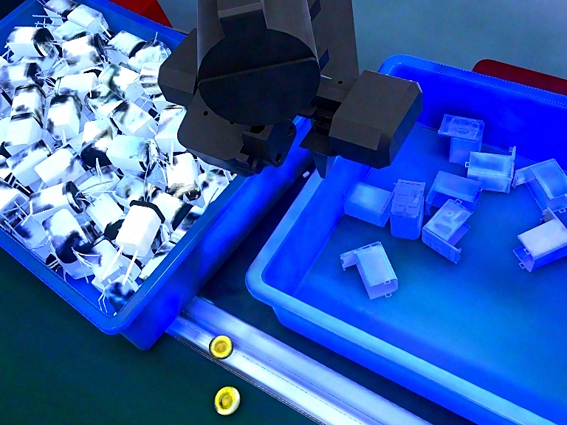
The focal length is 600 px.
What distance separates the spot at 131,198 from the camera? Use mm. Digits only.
581
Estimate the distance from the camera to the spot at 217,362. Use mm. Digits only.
530
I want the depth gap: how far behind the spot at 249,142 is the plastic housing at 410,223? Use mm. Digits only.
187
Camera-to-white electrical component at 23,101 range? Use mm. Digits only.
648
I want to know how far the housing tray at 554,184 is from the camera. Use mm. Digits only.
531
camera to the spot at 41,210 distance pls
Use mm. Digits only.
564
